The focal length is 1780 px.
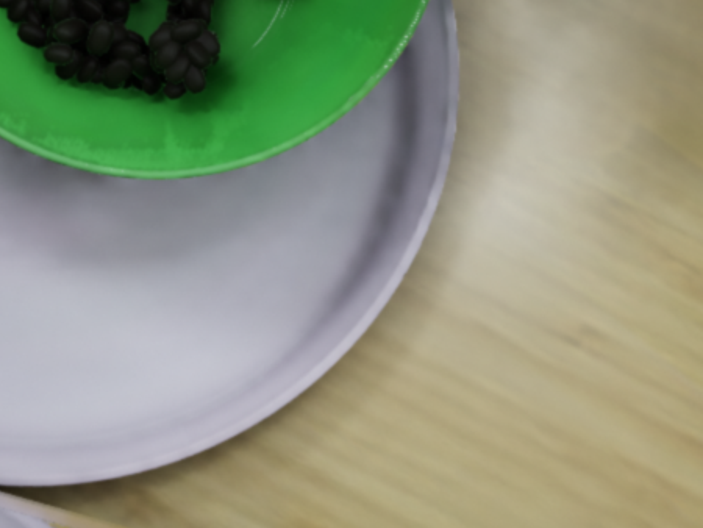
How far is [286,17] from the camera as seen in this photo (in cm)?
54.1

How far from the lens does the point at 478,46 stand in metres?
0.55

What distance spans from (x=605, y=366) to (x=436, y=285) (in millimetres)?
57

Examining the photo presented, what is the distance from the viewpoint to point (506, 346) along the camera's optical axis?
0.54 meters

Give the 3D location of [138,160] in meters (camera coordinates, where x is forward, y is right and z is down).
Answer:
(0.486, -0.058, -0.028)

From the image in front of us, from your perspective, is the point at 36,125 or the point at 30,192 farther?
the point at 30,192

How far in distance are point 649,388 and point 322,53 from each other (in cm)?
14.3

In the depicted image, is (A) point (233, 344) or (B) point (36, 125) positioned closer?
(B) point (36, 125)

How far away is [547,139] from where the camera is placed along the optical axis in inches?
21.72

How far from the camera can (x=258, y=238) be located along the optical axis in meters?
0.54

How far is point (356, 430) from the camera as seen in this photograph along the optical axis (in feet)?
1.76

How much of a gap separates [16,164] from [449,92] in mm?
131

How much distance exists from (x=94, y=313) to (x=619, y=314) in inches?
6.29

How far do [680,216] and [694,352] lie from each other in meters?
0.04

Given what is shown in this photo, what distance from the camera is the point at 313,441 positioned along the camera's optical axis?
535mm

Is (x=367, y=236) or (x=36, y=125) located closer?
(x=36, y=125)

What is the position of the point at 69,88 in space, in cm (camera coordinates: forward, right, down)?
(52.8, -8.4, -5.2)

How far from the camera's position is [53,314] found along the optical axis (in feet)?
1.74

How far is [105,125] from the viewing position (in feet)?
1.69

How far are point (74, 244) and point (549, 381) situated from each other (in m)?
0.15

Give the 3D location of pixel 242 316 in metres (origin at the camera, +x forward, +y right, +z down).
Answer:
(0.534, -0.033, 0.016)
